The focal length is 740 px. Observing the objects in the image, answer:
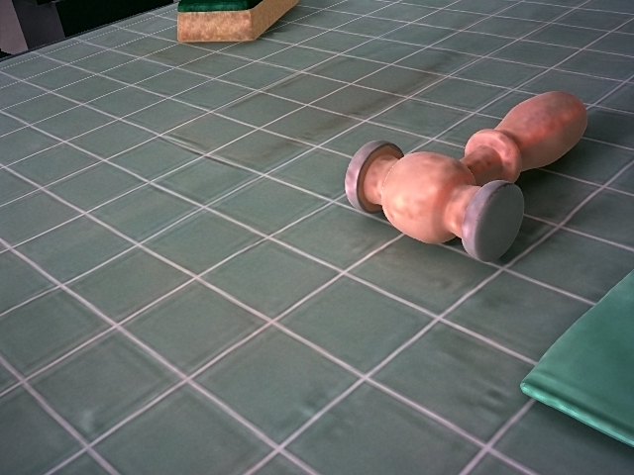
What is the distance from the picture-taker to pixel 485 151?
319 millimetres

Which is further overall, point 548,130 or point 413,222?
point 548,130

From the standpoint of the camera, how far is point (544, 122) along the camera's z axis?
13.01 inches

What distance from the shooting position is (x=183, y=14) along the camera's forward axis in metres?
0.587

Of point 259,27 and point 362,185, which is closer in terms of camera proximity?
point 362,185

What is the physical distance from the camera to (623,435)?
0.677ft

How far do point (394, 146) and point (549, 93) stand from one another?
0.278 ft

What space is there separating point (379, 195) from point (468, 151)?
0.167 ft

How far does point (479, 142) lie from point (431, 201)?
0.181ft

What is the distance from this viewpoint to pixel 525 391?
0.741ft

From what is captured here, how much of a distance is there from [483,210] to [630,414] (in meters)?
0.089

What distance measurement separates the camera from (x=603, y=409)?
0.700 ft

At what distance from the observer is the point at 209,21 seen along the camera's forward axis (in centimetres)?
58.2

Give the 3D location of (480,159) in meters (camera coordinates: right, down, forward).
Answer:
(0.070, -0.033, 0.315)

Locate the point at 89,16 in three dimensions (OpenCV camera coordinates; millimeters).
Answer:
(-252, -245, 818)

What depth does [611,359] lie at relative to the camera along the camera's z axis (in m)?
0.229

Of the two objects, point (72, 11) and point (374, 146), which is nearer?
point (374, 146)

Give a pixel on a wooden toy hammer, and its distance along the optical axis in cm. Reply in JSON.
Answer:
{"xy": [420, 184], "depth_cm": 28.7}
